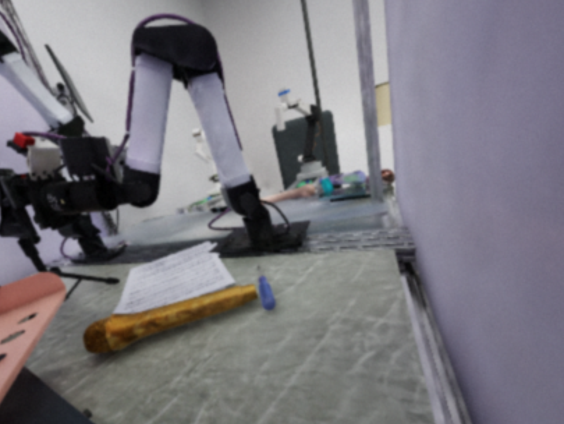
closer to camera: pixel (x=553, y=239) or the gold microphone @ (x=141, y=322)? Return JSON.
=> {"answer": "pixel (x=553, y=239)"}
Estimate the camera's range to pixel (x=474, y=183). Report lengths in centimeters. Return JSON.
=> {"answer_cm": 17.0}
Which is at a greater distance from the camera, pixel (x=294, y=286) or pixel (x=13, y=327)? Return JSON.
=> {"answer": "pixel (x=294, y=286)"}
